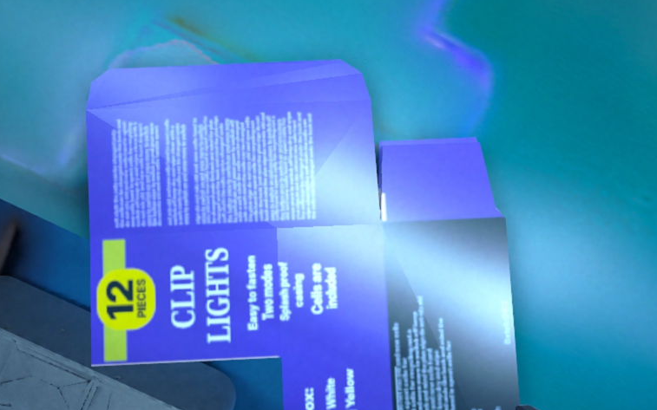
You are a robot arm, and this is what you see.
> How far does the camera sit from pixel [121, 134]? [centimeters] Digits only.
15.2
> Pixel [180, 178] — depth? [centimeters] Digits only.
15.2
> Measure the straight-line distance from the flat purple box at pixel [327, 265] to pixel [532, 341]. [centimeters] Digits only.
7.6
